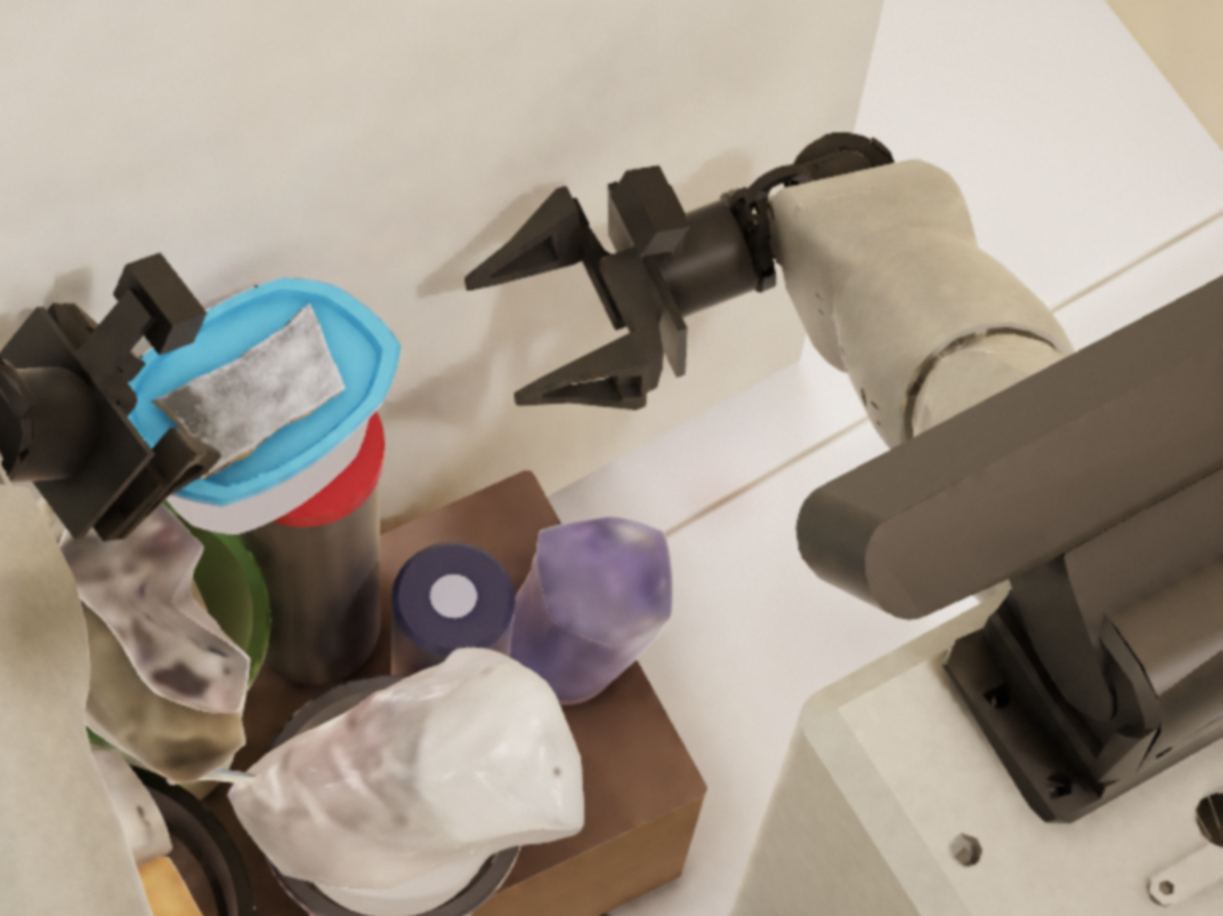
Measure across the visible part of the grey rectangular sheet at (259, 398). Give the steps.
Actual size ≈ 4.7 cm
Edges: (236, 360), (278, 429)
Size in the image = √((278 - 236)² + (429 - 360)²) = 81 px
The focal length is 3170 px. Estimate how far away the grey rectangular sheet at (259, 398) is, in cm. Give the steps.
Depth = focal length · actual size / size in the image = 3170 · 4.7 / 81 = 183.9 cm
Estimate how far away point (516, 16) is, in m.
1.703
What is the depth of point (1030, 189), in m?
2.454
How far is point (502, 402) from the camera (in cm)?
214.6
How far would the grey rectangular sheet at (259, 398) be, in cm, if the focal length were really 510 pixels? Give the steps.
Depth = focal length · actual size / size in the image = 510 · 4.7 / 81 = 29.6 cm
